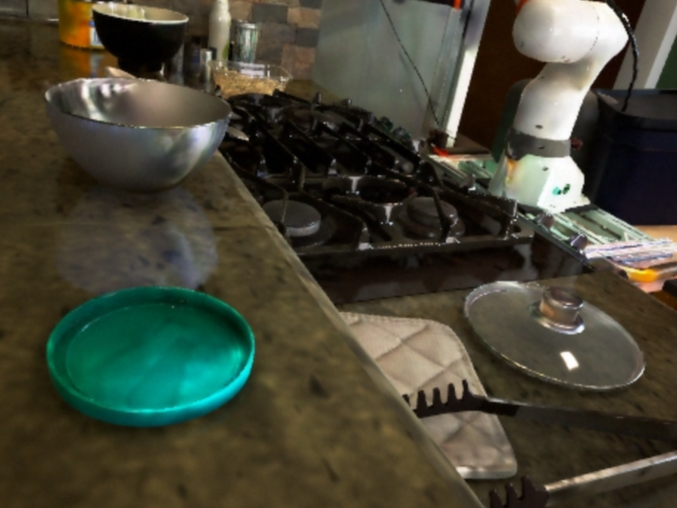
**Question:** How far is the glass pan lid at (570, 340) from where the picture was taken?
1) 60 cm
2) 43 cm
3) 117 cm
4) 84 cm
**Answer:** 1)

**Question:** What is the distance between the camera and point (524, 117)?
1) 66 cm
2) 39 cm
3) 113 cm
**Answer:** 3)

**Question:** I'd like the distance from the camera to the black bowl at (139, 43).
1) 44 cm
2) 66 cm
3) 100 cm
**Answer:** 2)

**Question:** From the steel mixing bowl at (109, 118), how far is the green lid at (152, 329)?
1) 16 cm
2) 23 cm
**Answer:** 2)

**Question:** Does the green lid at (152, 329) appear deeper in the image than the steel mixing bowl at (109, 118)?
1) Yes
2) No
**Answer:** 2)

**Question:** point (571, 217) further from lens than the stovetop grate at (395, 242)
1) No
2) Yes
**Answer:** 2)

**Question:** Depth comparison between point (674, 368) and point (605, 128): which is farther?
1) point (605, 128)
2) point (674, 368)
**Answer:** 1)

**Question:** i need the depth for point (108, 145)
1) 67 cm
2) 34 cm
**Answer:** 2)

